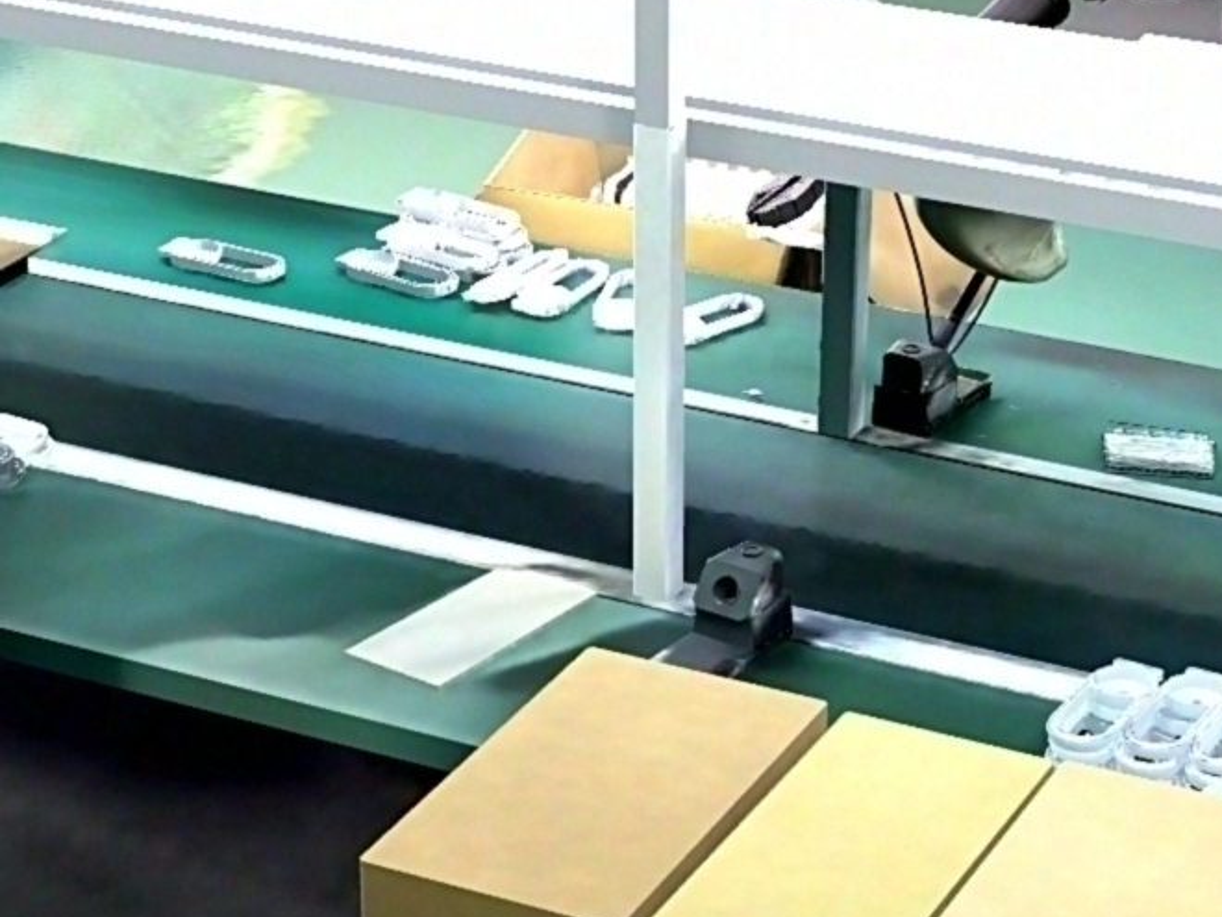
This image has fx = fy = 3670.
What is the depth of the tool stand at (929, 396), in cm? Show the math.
True size ≈ 10.2 cm
Edges: (920, 437), (942, 348)
Size in pixels = √((942 - 920)² + (437 - 348)²) = 92 px
Distance from the camera = focal length × true size / size in pixels = 3670 × 10.2 / 92 = 406.9 cm
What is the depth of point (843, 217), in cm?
399.4
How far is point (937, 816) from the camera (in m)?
2.943
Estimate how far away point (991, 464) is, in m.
4.032
